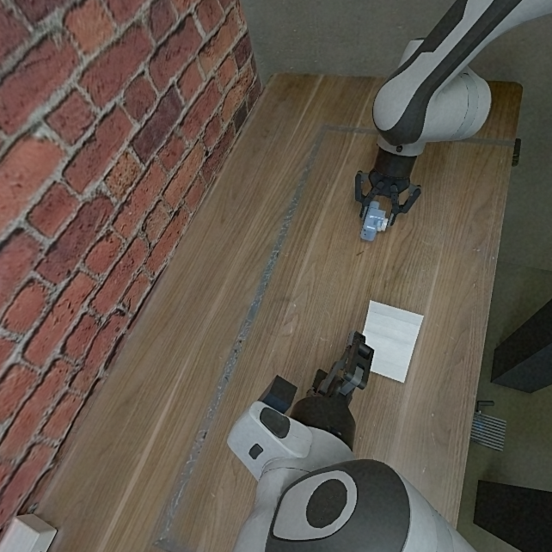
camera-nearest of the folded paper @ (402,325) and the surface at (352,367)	the surface at (352,367)
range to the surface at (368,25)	963 millimetres
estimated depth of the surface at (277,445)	325 millimetres
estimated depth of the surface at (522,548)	823 millimetres
